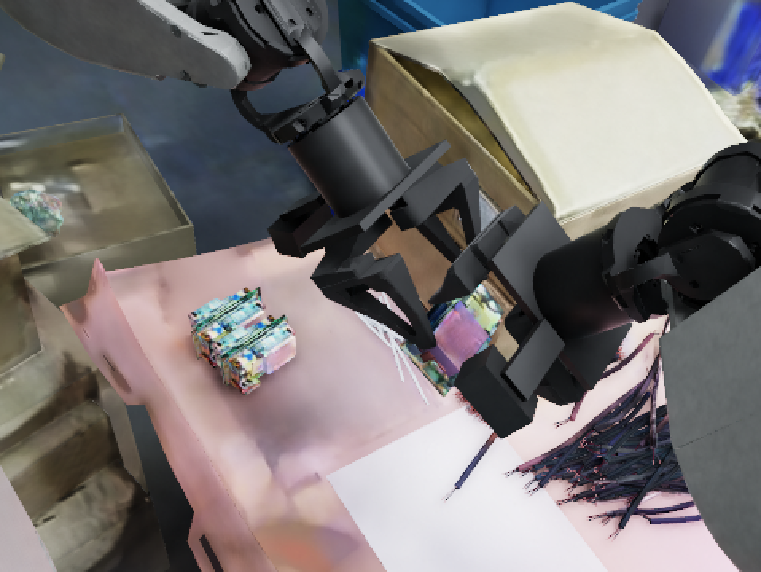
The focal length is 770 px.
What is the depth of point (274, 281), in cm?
96.1
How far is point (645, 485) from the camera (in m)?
0.86
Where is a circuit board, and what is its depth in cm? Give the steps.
Pixel: (257, 360)
Edge pixels: (226, 381), (294, 336)
Size in the image = √((294 − 226)² + (381 − 336)²) = 82 px
Real size ≈ 8.9 cm
Distance from the camera = focal length × real size ÷ size in the image = 770 × 8.9 ÷ 82 = 83.6 cm
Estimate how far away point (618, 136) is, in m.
0.81
